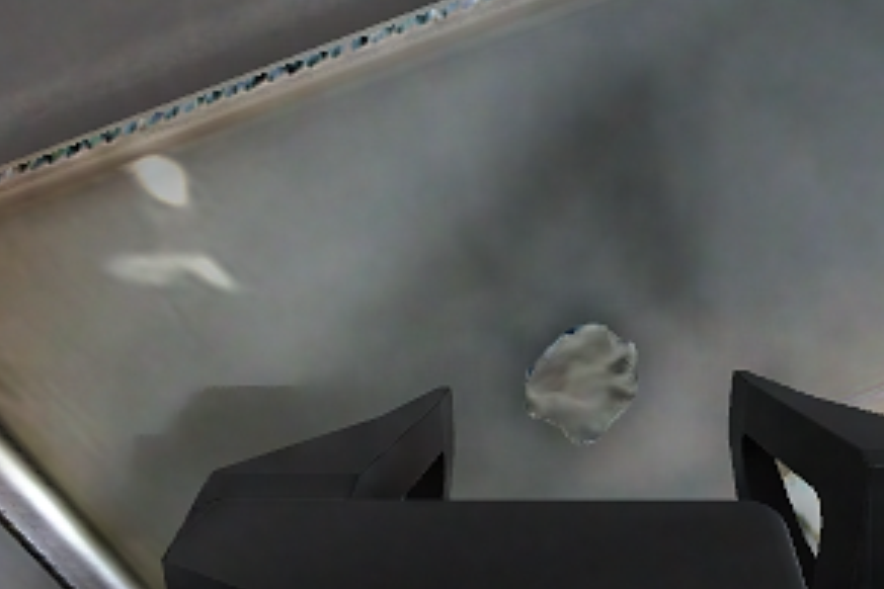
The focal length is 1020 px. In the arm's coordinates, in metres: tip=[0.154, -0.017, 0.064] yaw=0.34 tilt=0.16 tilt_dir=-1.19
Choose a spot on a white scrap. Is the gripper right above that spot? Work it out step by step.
White scrap: pixel (584, 396)
Where the gripper would land: (590, 375)
Offset right in the image ≈ -0.002 m
Offset up in the image ≈ -0.005 m
Image right, in the arm's axes = (cos(yaw), sin(yaw)) = (cos(0.34), sin(0.34)) = (0.943, 0.333)
Image up, in the arm's axes = (-sin(yaw), cos(yaw)) = (-0.333, 0.943)
Move = offset right × image right + offset up × image up = -0.002 × (0.943, 0.333) + (-0.005) × (-0.333, 0.943) = (0.000, -0.005) m
New position = tip + move = (0.154, -0.017) + (0.000, -0.005) = (0.154, -0.022) m
Distance to move = √(0.000² + (-0.005)²) = 0.005 m
Lined up (within 0.02 m)? 0.005 < 0.02, so yes
